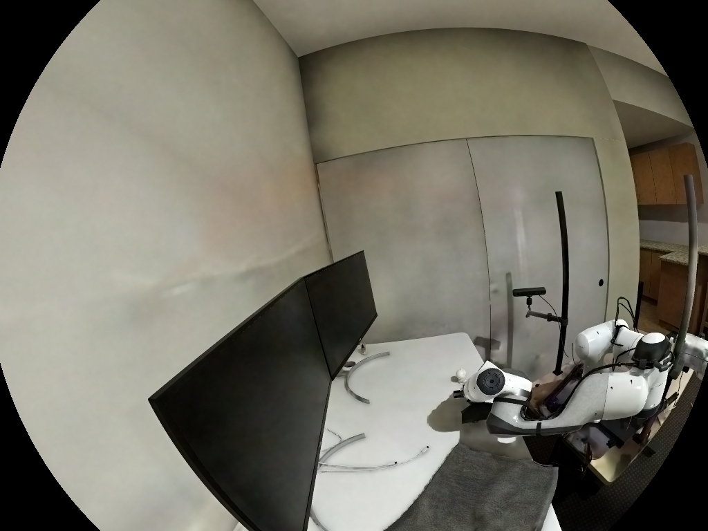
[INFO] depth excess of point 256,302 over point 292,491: 44.8 cm.
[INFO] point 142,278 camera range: 34.8 cm.
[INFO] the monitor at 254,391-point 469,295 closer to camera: The monitor at 254,391.
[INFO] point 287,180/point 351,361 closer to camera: Point 287,180.
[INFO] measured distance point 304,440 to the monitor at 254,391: 20.5 cm.
